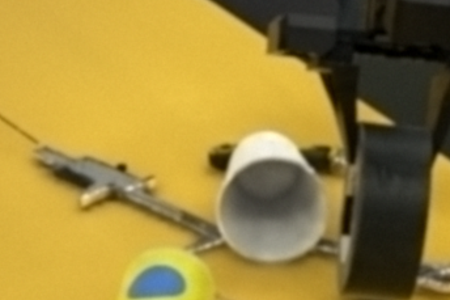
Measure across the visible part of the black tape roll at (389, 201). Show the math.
Physical size ≈ 12.3 cm
Edges: (375, 299), (394, 124)
Size in pixels = √((394 - 375)² + (299 - 124)²) = 176 px
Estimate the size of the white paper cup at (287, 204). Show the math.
Physical size ≈ 8.5 cm
Edges: (224, 182), (328, 219)
Size in pixels = √((328 - 224)² + (219 - 182)²) = 110 px
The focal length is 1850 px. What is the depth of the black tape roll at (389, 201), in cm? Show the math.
Depth = focal length · physical size / size in pixels = 1850 · 12.3 / 176 = 129.3 cm
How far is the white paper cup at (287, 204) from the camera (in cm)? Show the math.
Depth = focal length · physical size / size in pixels = 1850 · 8.5 / 110 = 143.0 cm
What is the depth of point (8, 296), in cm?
137.2
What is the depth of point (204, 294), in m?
1.28
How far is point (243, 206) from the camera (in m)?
1.48
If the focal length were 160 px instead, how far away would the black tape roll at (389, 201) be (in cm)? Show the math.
Depth = focal length · physical size / size in pixels = 160 · 12.3 / 176 = 11.2 cm
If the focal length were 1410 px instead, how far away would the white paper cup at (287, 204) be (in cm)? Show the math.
Depth = focal length · physical size / size in pixels = 1410 · 8.5 / 110 = 109.0 cm
